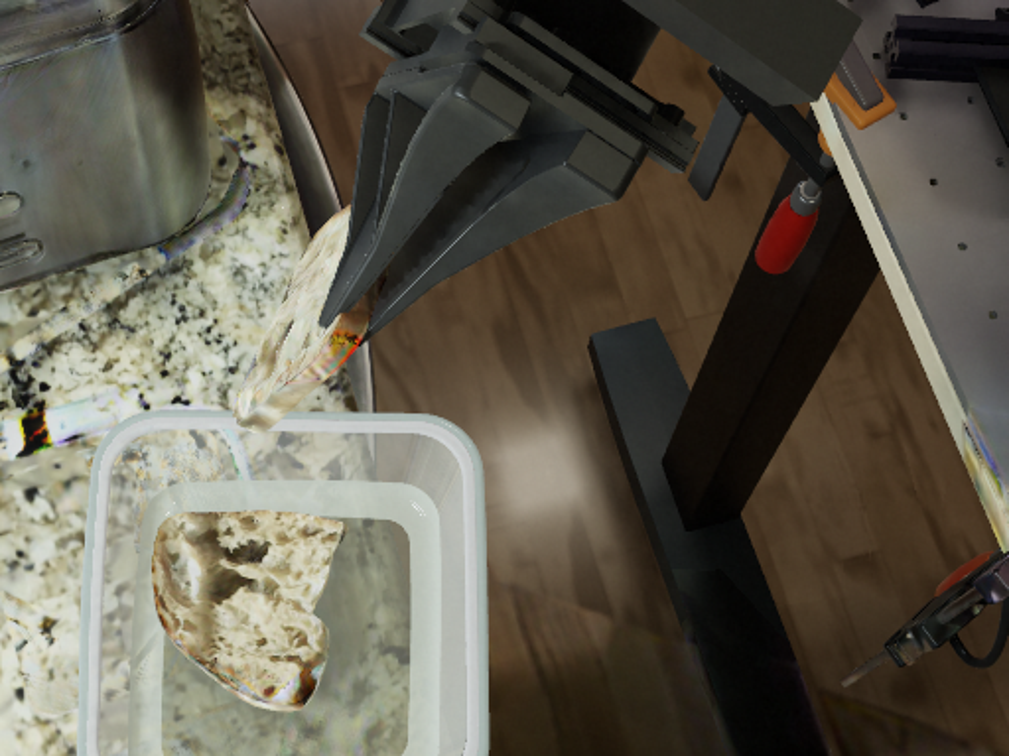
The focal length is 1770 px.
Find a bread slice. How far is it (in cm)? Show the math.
Position in the image: (276, 658)
Endpoints: (227, 690), (255, 510)
Apparent span = √((255 - 227)² + (690 - 510)²) = 182 px
Real span ≈ 8.0 cm
Depth = focal length × real span / apparent span = 1770 × 8.0 / 182 = 77.8 cm
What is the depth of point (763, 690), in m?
1.62
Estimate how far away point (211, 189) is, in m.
0.86
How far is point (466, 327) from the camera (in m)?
1.84
